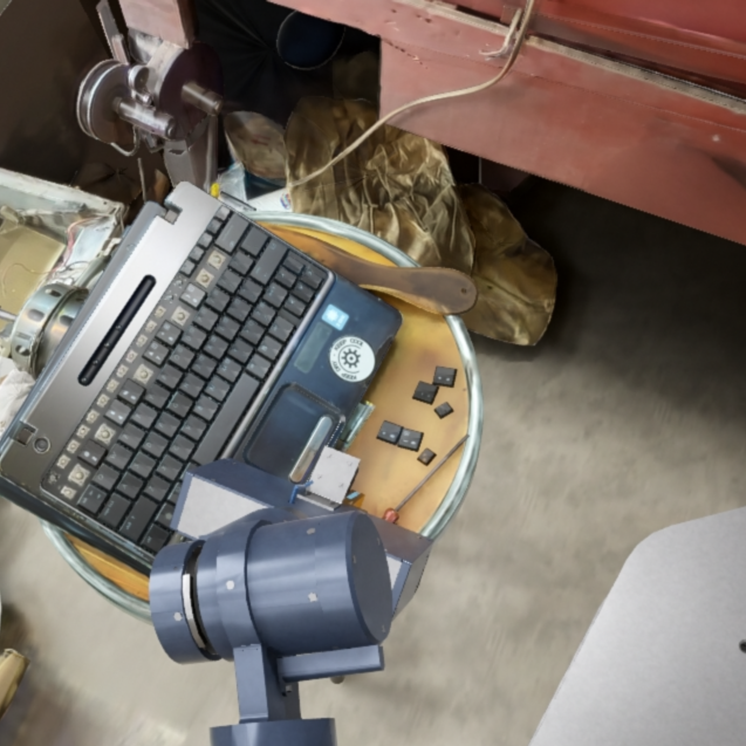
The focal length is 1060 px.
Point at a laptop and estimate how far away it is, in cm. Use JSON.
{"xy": [319, 342], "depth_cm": 86.3}
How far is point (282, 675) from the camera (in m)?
0.515
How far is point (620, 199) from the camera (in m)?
1.085
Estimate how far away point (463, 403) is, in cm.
87.6
